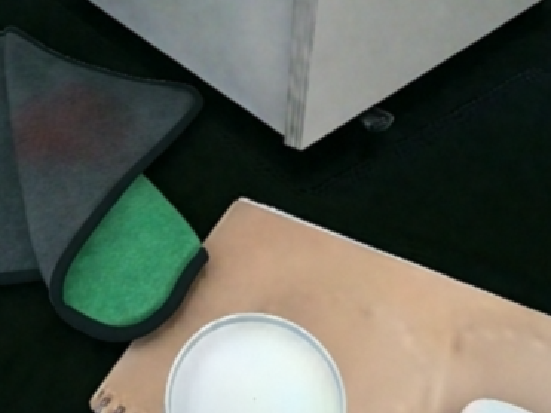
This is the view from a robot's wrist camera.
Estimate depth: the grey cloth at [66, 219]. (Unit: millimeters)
Maybe 253 mm.
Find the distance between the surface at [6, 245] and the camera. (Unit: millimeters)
Around 257 mm.
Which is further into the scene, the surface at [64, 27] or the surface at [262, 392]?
The surface at [64, 27] is the farther one.
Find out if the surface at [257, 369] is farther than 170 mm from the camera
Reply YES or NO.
NO.
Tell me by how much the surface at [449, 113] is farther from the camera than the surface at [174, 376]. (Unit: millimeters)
The surface at [449, 113] sits 238 mm further back.
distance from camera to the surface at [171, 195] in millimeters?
Maybe 296 mm.
